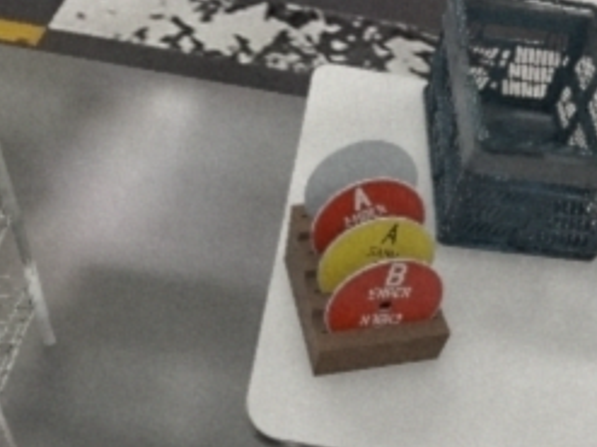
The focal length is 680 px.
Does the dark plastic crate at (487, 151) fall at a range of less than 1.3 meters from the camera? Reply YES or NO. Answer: YES
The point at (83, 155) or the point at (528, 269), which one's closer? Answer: the point at (528, 269)
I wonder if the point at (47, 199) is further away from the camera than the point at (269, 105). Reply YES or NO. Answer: NO
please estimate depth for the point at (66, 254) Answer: approx. 1.67 meters
